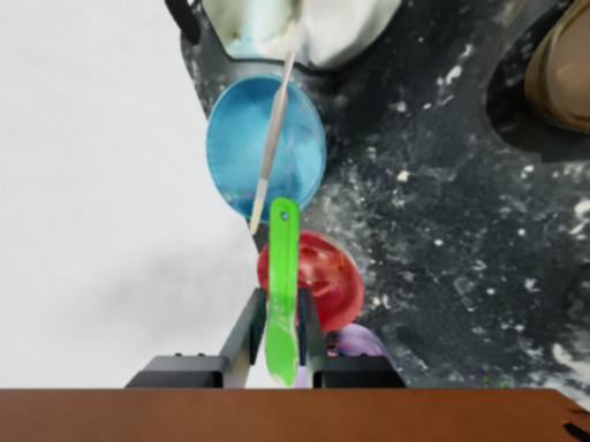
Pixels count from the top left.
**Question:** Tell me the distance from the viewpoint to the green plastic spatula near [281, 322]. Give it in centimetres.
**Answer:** 13.5 centimetres.

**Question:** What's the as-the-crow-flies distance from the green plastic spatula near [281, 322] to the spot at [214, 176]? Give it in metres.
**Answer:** 0.134 metres.

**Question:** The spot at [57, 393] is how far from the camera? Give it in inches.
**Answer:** 1.9 inches.

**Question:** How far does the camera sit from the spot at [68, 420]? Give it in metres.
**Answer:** 0.043 metres.

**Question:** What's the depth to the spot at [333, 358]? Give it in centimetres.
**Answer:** 6.4 centimetres.

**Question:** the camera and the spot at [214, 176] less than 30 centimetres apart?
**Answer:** Yes.

